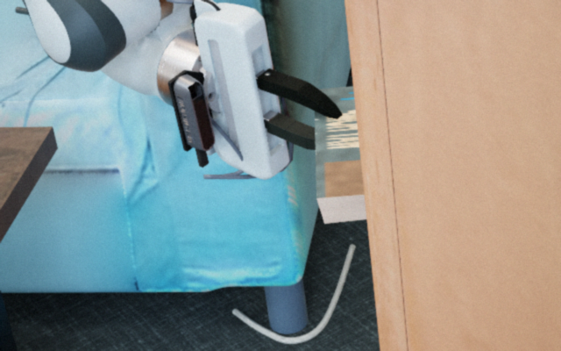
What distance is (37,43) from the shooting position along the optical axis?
199.1 cm

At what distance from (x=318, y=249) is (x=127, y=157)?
1.517 feet

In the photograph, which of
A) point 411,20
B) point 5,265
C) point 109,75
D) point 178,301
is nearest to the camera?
point 411,20

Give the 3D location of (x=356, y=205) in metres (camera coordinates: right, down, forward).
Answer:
(0.070, 0.028, 1.237)

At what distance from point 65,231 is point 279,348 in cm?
36.1

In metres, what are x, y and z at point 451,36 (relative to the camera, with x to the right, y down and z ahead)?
(0.099, -0.080, 0.770)

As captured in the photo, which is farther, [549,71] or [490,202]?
[490,202]

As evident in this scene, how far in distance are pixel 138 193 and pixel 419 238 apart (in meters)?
1.08

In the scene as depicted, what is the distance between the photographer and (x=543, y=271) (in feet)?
2.79

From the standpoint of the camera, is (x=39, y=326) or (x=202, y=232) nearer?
(x=202, y=232)

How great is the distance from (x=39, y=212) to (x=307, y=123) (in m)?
0.42

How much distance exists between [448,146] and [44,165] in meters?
0.85

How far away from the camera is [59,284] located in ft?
6.58

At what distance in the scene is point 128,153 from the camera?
6.097 feet

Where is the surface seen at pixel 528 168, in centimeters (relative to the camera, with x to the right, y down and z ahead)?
(15.0, -0.5, 81.0)

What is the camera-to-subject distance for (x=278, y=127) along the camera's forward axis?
1.39 metres

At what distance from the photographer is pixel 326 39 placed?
7.028 ft

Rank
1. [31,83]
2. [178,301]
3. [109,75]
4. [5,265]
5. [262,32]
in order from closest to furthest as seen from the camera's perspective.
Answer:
[262,32] < [109,75] < [31,83] < [5,265] < [178,301]

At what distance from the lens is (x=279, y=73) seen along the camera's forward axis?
1.37 m

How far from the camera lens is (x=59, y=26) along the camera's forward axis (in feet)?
4.43

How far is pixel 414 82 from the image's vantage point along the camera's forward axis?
790 mm

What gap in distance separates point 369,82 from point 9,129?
88.9 centimetres

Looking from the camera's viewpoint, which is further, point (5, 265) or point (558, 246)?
point (5, 265)
